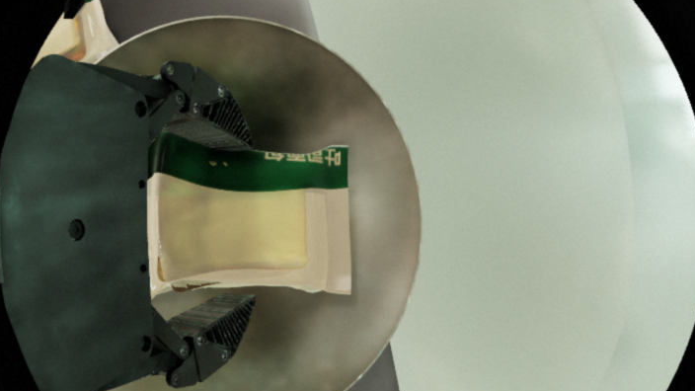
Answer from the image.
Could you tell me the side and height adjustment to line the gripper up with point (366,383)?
right 8 cm, down 23 cm
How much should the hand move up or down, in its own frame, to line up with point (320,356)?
down 11 cm
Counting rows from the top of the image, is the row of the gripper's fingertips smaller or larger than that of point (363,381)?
smaller
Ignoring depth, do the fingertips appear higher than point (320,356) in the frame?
yes
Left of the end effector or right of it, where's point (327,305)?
right
